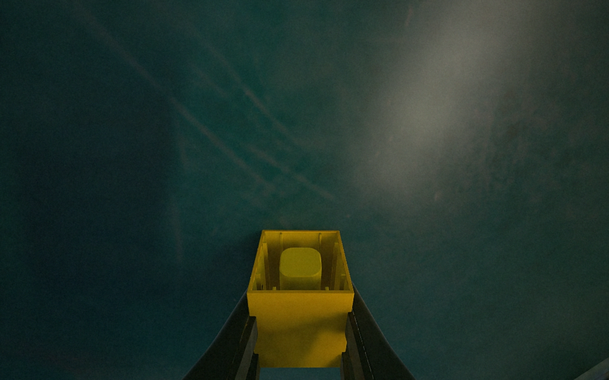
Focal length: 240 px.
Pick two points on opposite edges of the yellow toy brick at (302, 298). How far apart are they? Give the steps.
Actual size ≈ 3.1 cm
Edge pixels: (247, 298), (353, 298)
Size in pixels = 353 - 247 = 106 px
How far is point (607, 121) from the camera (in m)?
0.081
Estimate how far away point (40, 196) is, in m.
0.090
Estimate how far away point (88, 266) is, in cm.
10.6
